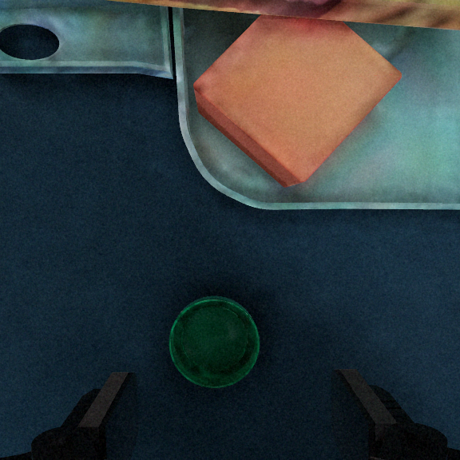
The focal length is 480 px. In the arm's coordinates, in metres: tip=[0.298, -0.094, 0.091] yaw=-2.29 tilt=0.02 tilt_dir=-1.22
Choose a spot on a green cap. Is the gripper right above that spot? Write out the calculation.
Green cap: pixel (201, 354)
Spot straight below the gripper: (229, 340)
Offset right in the picture ≈ -0.012 m
Offset up in the picture ≈ -0.006 m
Picture right, in the arm's axes = (cos(yaw), sin(yaw)) = (cos(-2.29), sin(-2.29)) = (-0.659, -0.752)
Picture up, in the arm's axes = (-sin(yaw), cos(yaw)) = (0.752, -0.659)
Move = offset right × picture right + offset up × picture up = -0.012 × (-0.659, -0.752) + (-0.006) × (0.752, -0.659) = (0.003, 0.013) m
Goal = tip + move = (0.298, -0.094) + (0.003, 0.013) = (0.301, -0.081) m
Distance to move = √(0.003² + 0.013²) = 0.013 m
Lined up (within 0.02 m)? 0.013 < 0.02, so yes
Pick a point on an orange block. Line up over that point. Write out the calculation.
Orange block: pixel (330, 83)
Spot straight below the gripper: (229, 340)
Offset right in the picture ≈ 0.034 m
Offset up in the picture ≈ 0.100 m
Picture right, in the arm's axes = (cos(yaw), sin(yaw)) = (cos(-2.29), sin(-2.29)) = (-0.659, -0.752)
Picture up, in the arm's axes = (-sin(yaw), cos(yaw)) = (0.752, -0.659)
Move = offset right × picture right + offset up × picture up = 0.034 × (-0.659, -0.752) + 0.100 × (0.752, -0.659) = (0.053, -0.091) m
Goal = tip + move = (0.298, -0.094) + (0.053, -0.091) = (0.351, -0.185) m
Distance to move = √(0.053² + (-0.091)²) = 0.105 m
Already lined up (within 0.02 m)? 0.105 ≥ 0.02, so no
